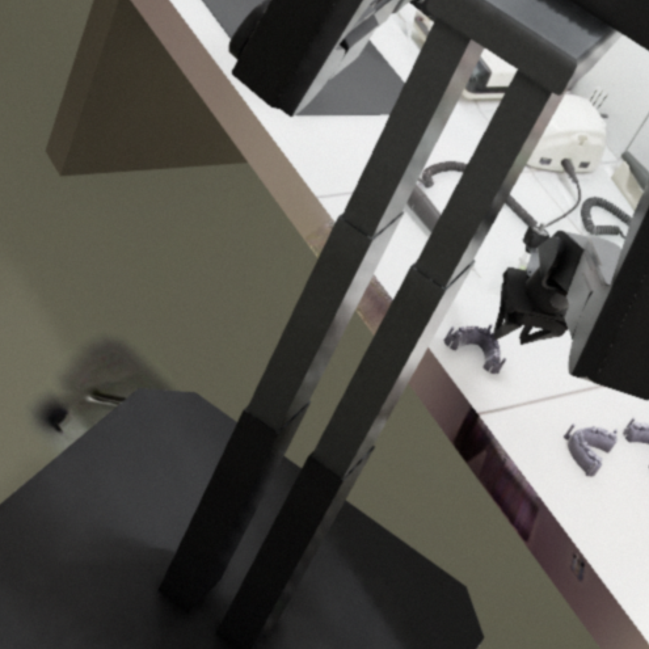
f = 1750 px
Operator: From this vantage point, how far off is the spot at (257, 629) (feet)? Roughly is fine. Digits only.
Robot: 7
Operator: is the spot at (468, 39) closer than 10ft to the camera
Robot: Yes.
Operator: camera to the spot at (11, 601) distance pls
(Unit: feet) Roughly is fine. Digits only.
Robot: 7
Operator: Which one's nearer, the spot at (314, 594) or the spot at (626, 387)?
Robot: spot at (626, 387)
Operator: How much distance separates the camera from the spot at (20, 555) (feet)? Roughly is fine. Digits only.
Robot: 7
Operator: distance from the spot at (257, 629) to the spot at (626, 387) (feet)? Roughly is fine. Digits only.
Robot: 2
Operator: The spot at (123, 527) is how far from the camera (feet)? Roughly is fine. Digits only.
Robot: 8
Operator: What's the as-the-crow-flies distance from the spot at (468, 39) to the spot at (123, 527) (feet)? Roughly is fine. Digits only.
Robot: 3
